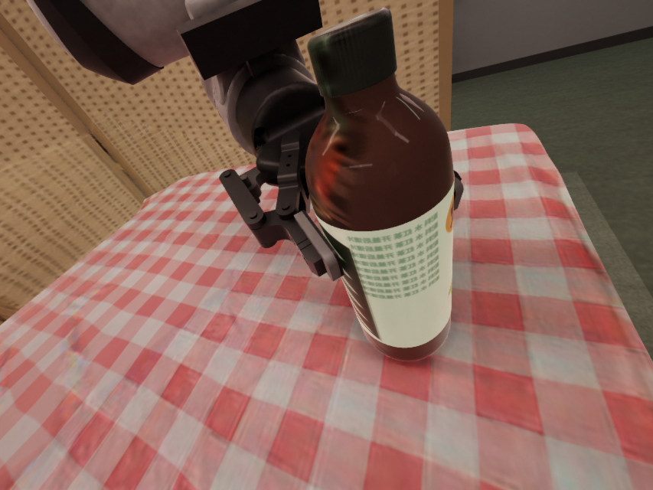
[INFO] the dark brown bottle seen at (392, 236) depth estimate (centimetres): 10.5
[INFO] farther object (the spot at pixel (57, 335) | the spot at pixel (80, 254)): spot at pixel (80, 254)
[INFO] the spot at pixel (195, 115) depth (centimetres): 70.3
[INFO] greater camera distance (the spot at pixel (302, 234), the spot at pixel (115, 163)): spot at pixel (115, 163)
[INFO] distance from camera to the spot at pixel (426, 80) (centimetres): 69.2
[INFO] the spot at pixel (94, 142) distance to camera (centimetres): 77.3
